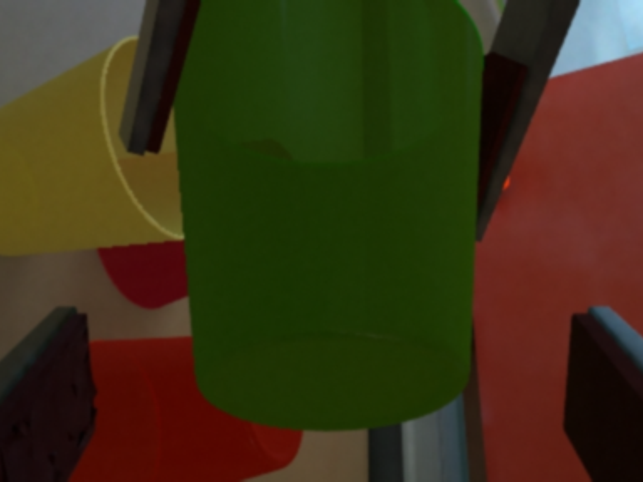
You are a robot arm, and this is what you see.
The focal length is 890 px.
> Check which of the spot at pixel x=25, y=407 and the spot at pixel x=148, y=20 is farther from the camera.
spot at pixel x=148, y=20
> Work out which of the spot at pixel x=531, y=97 and the spot at pixel x=454, y=479 is closer to the camera.
spot at pixel x=531, y=97
> Which object, the spot at pixel x=36, y=30 or the spot at pixel x=516, y=121, has more distance to the camera?
spot at pixel x=36, y=30
> Depth reading at the spot at pixel x=392, y=466 (meters)?
0.673
